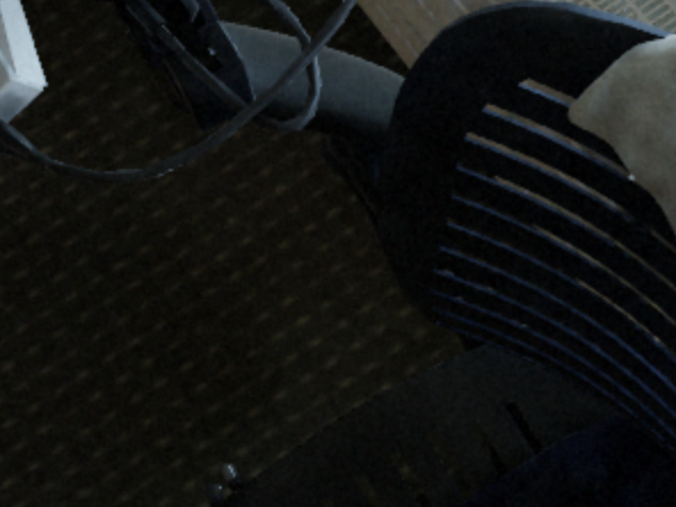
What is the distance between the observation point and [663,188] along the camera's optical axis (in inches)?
35.42

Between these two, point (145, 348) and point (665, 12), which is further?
point (145, 348)

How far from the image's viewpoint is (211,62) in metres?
0.85

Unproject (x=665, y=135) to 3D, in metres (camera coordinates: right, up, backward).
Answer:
(0.137, 0.049, -0.886)

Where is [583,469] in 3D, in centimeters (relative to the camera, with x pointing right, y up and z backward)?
(14.1, -12.4, -120.8)

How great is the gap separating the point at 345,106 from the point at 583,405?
32.3cm

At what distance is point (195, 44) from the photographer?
0.85 m

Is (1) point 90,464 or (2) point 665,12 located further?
(1) point 90,464

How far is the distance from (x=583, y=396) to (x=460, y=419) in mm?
75

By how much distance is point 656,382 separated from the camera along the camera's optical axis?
104.1cm

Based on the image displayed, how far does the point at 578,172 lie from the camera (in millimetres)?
962

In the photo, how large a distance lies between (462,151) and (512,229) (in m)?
0.05

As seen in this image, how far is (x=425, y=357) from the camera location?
1.75 meters

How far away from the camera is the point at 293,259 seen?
181.3 cm

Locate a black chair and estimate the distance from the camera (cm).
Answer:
(377,151), 111.1 cm

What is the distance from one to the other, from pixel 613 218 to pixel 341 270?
840mm

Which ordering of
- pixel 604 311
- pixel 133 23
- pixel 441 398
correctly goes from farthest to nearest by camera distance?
1. pixel 441 398
2. pixel 604 311
3. pixel 133 23

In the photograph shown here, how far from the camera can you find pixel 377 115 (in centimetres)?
104.8
